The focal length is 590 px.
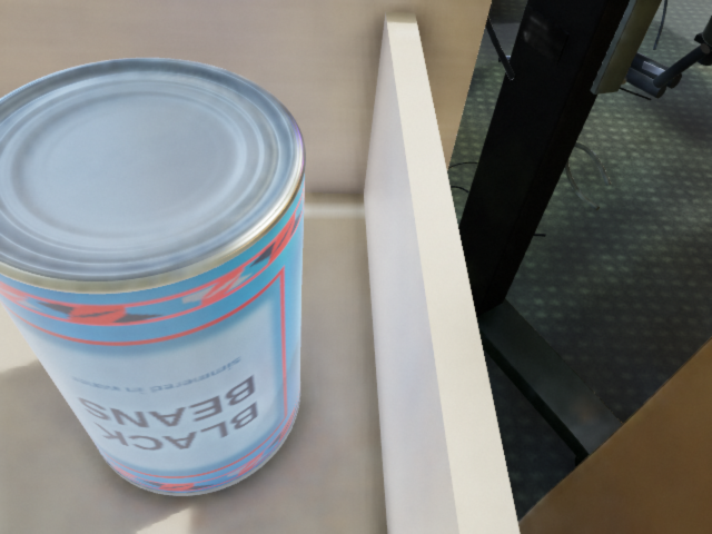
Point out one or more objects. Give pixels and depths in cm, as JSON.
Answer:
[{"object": "blue can", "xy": [199, 401], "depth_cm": 14.8}]

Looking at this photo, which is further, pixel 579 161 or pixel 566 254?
pixel 579 161

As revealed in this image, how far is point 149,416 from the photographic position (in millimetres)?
148

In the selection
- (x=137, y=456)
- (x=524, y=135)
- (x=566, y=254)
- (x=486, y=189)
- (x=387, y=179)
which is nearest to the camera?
(x=137, y=456)

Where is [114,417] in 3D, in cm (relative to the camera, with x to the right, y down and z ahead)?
(-6.1, 3.8, 15.1)

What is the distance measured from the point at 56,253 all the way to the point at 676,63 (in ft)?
4.100

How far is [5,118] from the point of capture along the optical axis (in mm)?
134

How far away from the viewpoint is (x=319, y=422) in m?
0.215

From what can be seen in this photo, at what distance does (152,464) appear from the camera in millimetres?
174

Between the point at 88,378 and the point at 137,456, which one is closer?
the point at 88,378

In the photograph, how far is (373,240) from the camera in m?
0.247

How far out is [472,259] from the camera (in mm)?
783

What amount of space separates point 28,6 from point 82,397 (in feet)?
0.490

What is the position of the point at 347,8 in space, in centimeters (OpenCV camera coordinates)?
(-0.3, -9.5, 21.7)

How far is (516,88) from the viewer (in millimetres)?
595

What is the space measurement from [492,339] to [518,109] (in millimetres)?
332

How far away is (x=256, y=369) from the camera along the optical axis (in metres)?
0.154

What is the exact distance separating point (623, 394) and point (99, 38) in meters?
0.839
